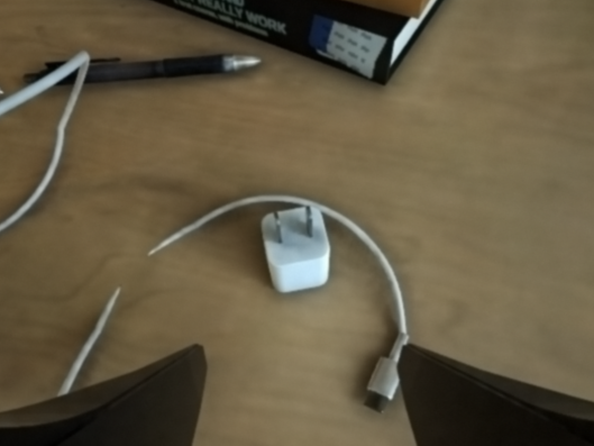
Q: Tell me if the pen at (144, 71) is farther away than the point at (222, 380).
A. Yes B. No
A: A
Q: Tell me if the book at (283, 21) is farther away than the small white wall plug at (293, 269).
A. No B. Yes
A: B
Q: Tell me if the point at (122, 189) is farther away than the point at (166, 325).
A. Yes B. No
A: A
Q: Tell me if the point at (73, 264) is farther away than the point at (439, 8).
A. Yes B. No
A: B
Q: Tell me if the point at (541, 231) is farther away than the point at (362, 81).
A. No B. Yes
A: A
